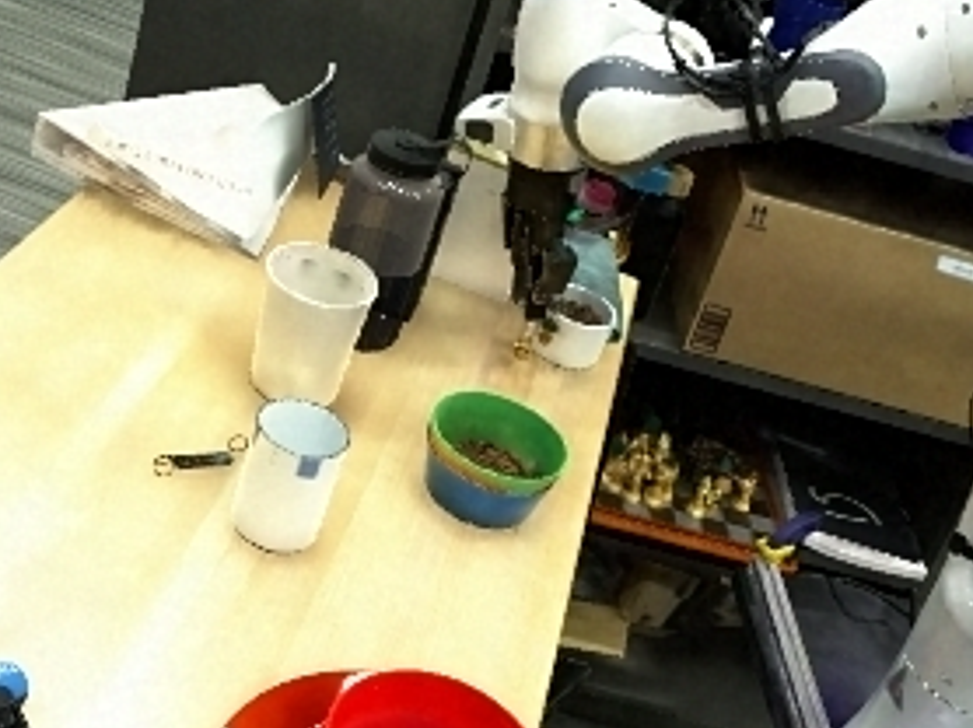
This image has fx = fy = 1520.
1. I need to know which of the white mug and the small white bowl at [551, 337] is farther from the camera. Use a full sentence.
Depth comparison of the white mug and the small white bowl at [551, 337]: the farther is the small white bowl.
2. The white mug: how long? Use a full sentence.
The physical length of the white mug comes to roughly 0.12 m.
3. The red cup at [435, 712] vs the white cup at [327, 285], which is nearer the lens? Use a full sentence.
Of the two, the red cup at [435, 712] and the white cup at [327, 285], the one nearest the camera is the red cup.
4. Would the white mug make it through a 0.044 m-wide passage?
No.
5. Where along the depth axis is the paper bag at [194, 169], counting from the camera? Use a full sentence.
Along the camera's viewing axis, the paper bag at [194, 169] is 1.55 m out.
